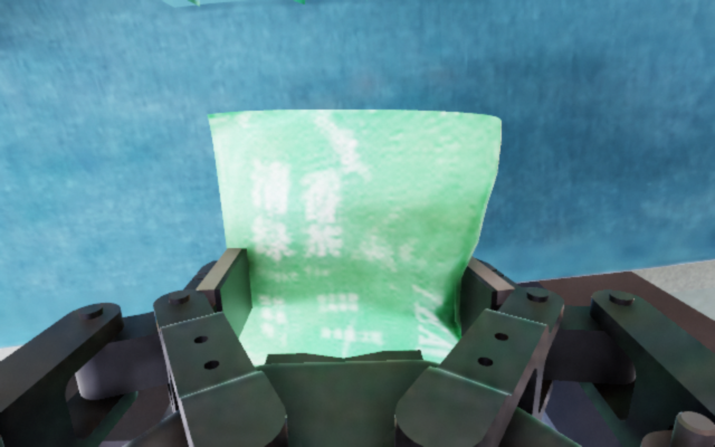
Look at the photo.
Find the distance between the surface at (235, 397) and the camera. 6.0 cm
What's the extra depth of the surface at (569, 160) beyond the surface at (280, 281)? 8.2 cm
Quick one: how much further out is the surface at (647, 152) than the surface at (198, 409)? 16.8 cm
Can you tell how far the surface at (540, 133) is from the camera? 22.1 cm
